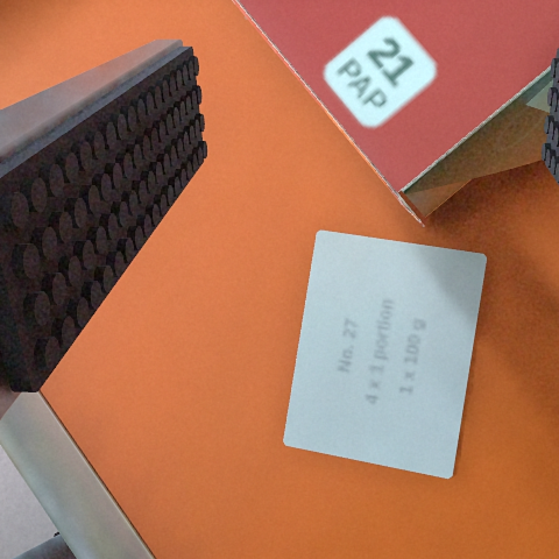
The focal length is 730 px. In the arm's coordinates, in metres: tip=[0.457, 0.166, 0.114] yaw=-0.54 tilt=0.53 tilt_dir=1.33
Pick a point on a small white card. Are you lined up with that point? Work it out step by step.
Small white card: at (360, 379)
Going straight down, the gripper lands at: (391, 127)
Gap right in the picture ≈ -0.017 m
Gap up in the picture ≈ -0.057 m
Picture right, in the arm's axes = (cos(yaw), sin(yaw)) = (cos(-0.54), sin(-0.54)) = (0.858, -0.514)
Picture up, in the arm's axes = (-sin(yaw), cos(yaw)) = (0.514, 0.858)
Move = gap right × picture right + gap up × picture up = -0.017 × (0.858, -0.514) + (-0.057) × (0.514, 0.858) = (-0.044, -0.040) m
New position = tip + move = (0.457, 0.166) + (-0.044, -0.040) = (0.413, 0.126) m
Distance to move = √((-0.044)² + (-0.040)²) = 0.059 m
Lined up (within 0.02 m)? 0.059 ≥ 0.02, so no
